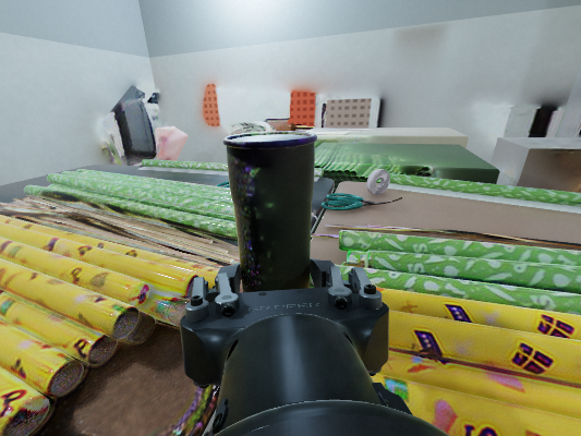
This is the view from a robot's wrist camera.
Is the yellow tube at <580, 361> at a shallower depth than the dark tumbler at <265, 192>? (Y/N)
=> N
How far does the camera sit from the green paper roll at <493, 192>?
=> approx. 62.6 cm
From the camera, how far is the spot at <246, 362>?
=> approx. 7.4 cm
Does the spot at <3, 304> appear deeper in the image than the spot at <164, 235>? (Y/N)
=> N
Find the distance between the spot at <19, 367> and the camera.
=> approx. 20.5 cm
Now determine: the spot at <141, 332> or the spot at <255, 201>, which is farther from the camera?
=> the spot at <141, 332>
Can you tell how far the spot at <105, 205> is from the camera?
=> approx. 55.5 cm
Checking: how far is the spot at <246, 362> from the green paper roll at <493, 192>?
=> approx. 72.4 cm
